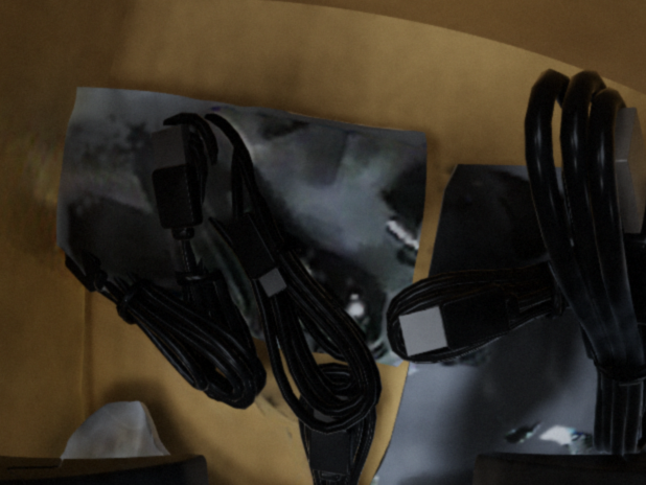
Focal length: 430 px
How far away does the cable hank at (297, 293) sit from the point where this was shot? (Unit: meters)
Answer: Roughly 0.120 m.
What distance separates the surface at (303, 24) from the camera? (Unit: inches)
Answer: About 5.0 in.
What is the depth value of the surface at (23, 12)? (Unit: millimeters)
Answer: Approximately 89 mm.
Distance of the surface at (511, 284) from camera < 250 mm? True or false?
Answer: True.
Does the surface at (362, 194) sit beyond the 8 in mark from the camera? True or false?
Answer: False.
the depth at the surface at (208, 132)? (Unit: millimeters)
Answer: The camera is 121 mm from the surface at (208, 132).
